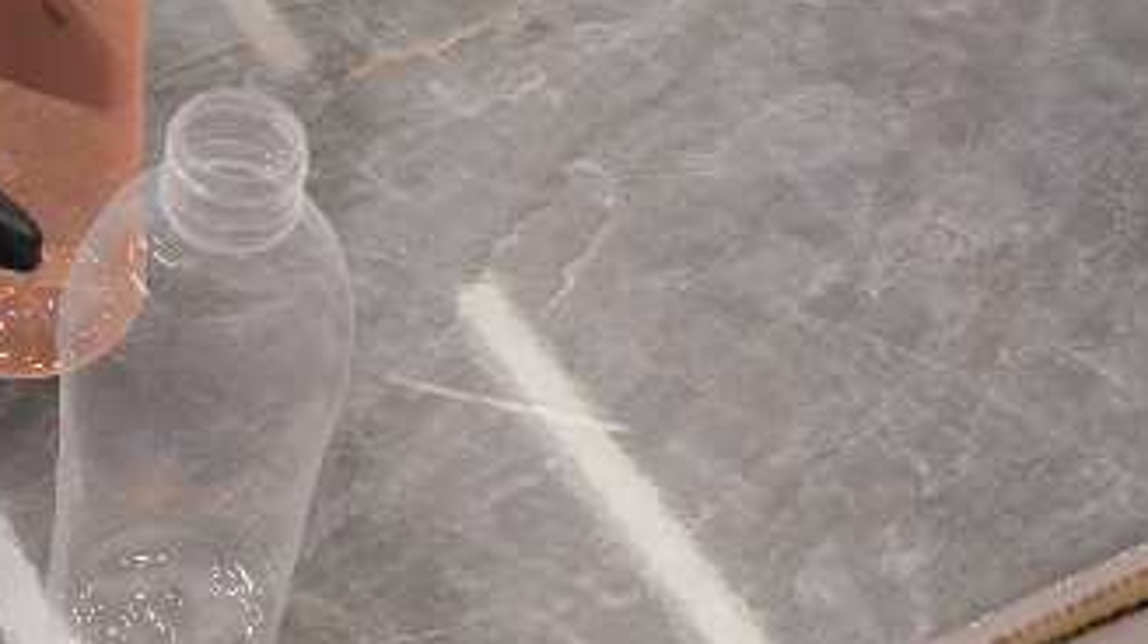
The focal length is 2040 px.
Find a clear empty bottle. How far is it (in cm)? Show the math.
Position in the image: (264, 288)
Opposite edges: (59, 399), (338, 408)
Apparent size = √((338 - 59)² + (408 - 399)²) = 279 px
Actual size ≈ 5.5 cm
Distance = focal length × actual size / apparent size = 2040 × 5.5 / 279 = 40.2 cm
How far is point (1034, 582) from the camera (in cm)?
57.1
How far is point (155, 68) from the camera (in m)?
0.614
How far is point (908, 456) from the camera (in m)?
0.589
